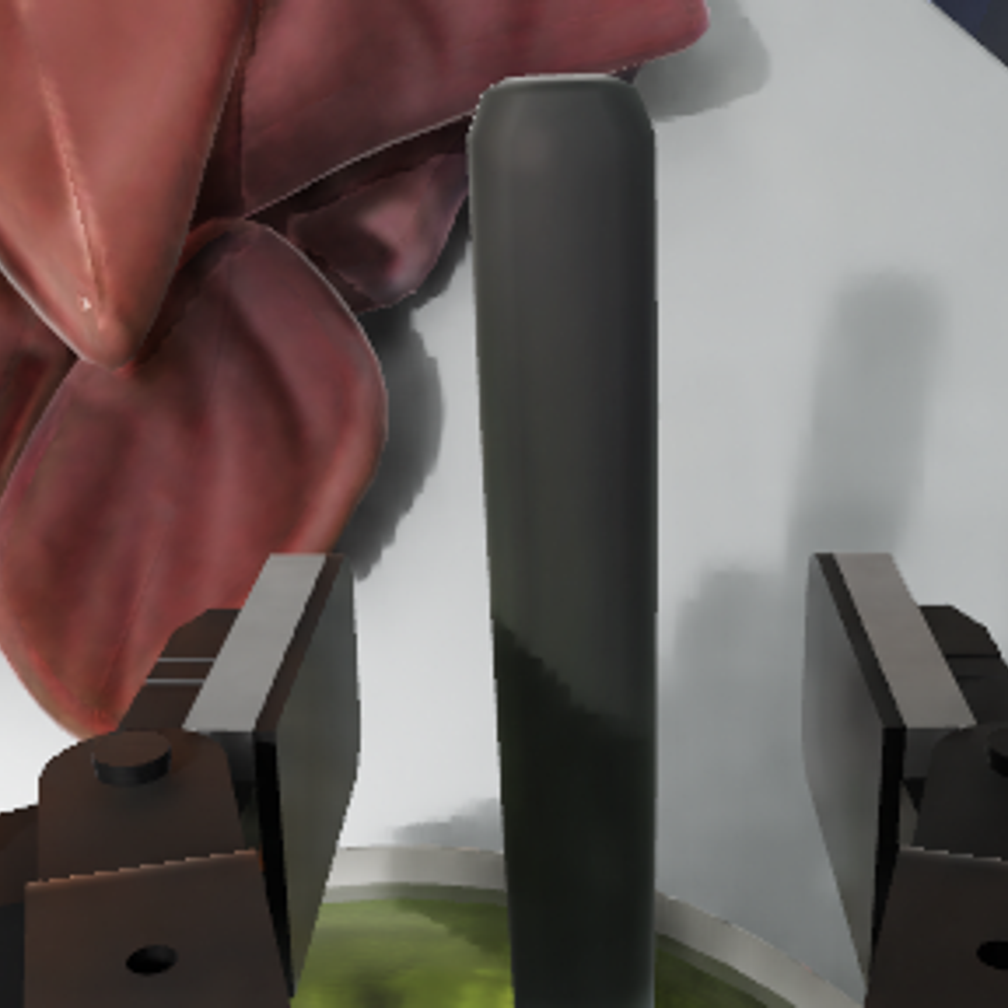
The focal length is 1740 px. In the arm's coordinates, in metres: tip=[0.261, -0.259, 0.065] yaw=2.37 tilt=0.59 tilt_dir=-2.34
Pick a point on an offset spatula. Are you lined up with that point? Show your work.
Offset spatula: at (547, 495)
Going straight down, the gripper lands at: (582, 700)
Gap right in the picture ≈ -0.003 m
Gap up in the picture ≈ 0.018 m
Picture right, in the arm's axes = (cos(yaw), sin(yaw)) = (cos(2.37), sin(2.37)) = (-0.717, 0.697)
Picture up, in the arm's axes = (-sin(yaw), cos(yaw)) = (-0.697, -0.717)
Move = gap right * picture right + gap up * picture up = -0.003 * (-0.717, 0.697) + 0.018 * (-0.697, -0.717) = (-0.010, -0.015) m
Goal = tip + move = (0.261, -0.259) + (-0.010, -0.015) = (0.251, -0.274) m
Length of the move = sqrt((-0.010)^2 + (-0.015)^2) = 0.018 m
Lined up (within 0.02 m)? 0.018 < 0.02, so yes
